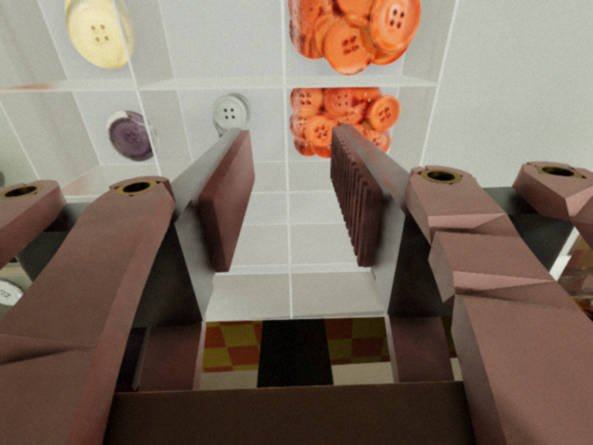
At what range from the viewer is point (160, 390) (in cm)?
4.5

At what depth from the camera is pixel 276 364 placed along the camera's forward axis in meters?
0.668

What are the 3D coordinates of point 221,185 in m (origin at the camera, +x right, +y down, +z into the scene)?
(-0.016, -0.008, 0.061)

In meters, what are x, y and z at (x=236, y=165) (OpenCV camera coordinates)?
(-0.016, -0.016, 0.078)

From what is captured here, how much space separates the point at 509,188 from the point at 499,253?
0.101 feet

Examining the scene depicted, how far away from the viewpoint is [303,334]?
71.5cm

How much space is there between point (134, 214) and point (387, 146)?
0.157m

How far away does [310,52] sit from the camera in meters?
0.143

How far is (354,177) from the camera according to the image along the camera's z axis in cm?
6.7

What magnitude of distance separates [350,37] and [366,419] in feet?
0.496

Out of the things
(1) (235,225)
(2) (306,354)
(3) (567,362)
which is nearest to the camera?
(3) (567,362)

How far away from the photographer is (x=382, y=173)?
0.197 feet

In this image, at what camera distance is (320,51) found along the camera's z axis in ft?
0.455

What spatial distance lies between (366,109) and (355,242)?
0.108 metres

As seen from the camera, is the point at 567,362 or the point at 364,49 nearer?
the point at 567,362

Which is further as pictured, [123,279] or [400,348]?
[400,348]

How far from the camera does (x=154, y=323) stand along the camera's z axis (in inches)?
2.12
